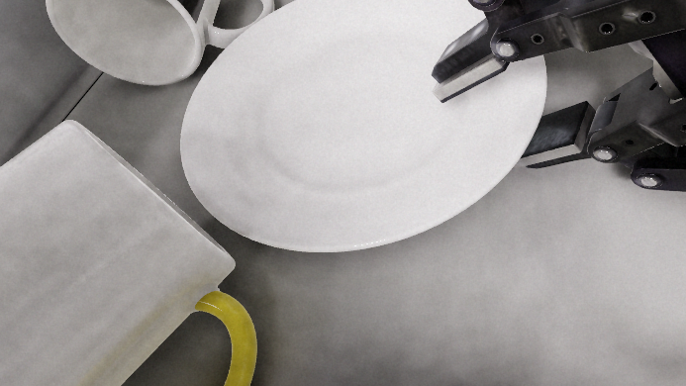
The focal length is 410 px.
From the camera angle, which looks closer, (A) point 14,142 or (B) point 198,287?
(B) point 198,287

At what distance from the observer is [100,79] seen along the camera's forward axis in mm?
310

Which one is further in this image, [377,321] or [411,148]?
[411,148]

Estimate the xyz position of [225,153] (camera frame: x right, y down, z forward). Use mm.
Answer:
(-58, -20, 211)

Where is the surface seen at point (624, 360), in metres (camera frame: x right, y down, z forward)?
(0.094, 0.056, 0.129)

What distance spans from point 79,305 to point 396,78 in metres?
0.171

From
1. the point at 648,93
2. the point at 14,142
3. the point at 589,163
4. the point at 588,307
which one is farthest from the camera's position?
the point at 14,142

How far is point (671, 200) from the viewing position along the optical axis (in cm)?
15.0

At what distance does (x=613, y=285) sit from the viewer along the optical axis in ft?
0.463

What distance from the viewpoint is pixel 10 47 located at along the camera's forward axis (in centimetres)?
27.8

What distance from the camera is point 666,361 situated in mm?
125

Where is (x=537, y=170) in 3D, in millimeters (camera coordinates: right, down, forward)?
(87, -10, 173)

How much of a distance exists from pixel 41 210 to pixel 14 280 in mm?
20

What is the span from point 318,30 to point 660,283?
0.219 m

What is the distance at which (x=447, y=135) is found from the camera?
19.0cm

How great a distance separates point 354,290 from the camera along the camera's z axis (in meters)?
0.169

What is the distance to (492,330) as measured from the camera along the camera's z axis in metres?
0.146

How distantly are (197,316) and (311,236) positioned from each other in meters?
0.063

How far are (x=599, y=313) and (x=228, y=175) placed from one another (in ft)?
0.545

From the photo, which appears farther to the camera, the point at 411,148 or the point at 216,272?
the point at 411,148

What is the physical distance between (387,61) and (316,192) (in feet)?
0.311

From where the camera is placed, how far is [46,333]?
125mm

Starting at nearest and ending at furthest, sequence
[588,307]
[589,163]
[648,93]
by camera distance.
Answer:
[648,93] < [588,307] < [589,163]
